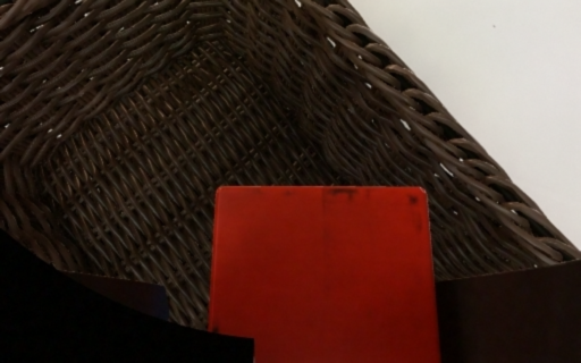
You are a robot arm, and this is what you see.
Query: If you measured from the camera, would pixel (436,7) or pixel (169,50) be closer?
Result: pixel (169,50)
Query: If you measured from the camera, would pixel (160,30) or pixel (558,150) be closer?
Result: pixel (160,30)
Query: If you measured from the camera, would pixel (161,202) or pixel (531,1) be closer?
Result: pixel (161,202)
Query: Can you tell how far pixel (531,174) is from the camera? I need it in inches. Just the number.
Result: 9.6
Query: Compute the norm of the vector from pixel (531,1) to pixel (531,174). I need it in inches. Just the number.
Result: 4.9
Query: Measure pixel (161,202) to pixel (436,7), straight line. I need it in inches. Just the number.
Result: 8.8
